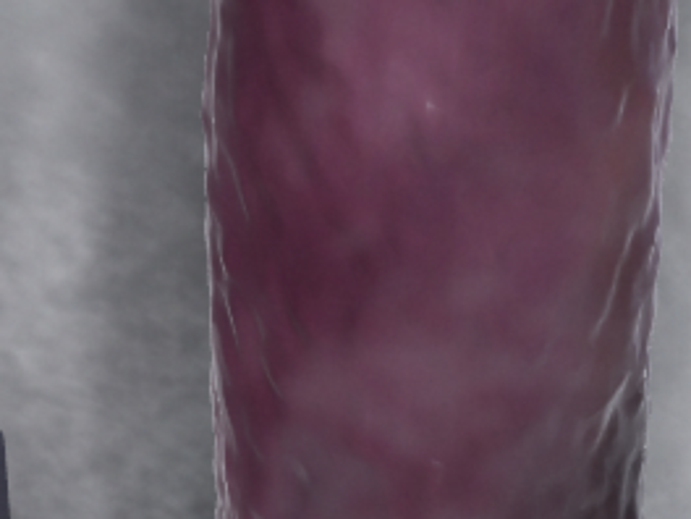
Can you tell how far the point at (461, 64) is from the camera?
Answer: Approx. 10.3 cm
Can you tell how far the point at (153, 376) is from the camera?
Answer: Approx. 15.9 cm
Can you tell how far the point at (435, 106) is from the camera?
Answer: Approx. 10.4 cm
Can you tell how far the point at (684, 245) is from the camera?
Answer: Approx. 14.9 cm
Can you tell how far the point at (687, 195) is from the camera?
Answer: Approx. 14.6 cm
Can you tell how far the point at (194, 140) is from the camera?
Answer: Approx. 14.5 cm
